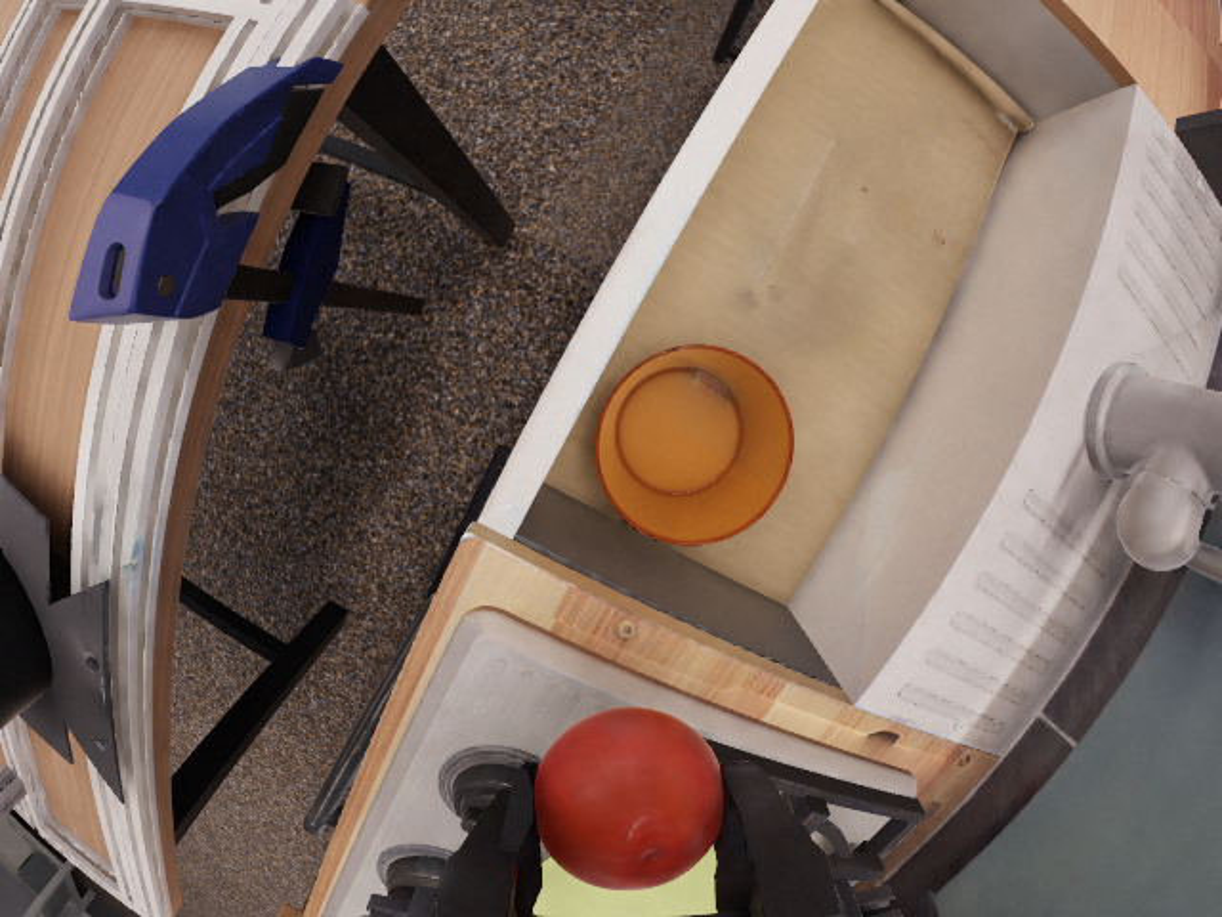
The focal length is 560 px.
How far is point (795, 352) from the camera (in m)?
0.253
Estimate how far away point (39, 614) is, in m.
0.141
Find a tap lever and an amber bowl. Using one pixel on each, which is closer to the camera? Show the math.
Tap lever: pixel (1148, 537), depth ≈ 12.6 cm
Amber bowl: pixel (655, 457), depth ≈ 25.6 cm
Depths: 12.6 < 25.6
Answer: tap lever
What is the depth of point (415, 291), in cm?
65.6
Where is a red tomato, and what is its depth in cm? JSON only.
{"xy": [657, 812], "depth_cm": 9.3}
